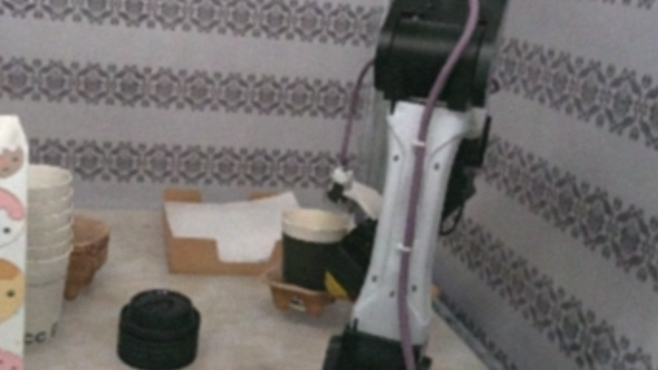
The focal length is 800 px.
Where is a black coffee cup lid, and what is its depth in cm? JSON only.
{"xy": [137, 319], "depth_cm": 86.9}
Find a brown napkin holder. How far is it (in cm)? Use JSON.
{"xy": [185, 250], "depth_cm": 110.9}
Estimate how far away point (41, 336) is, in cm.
88.7
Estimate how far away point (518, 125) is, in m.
1.056
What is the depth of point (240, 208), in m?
1.293
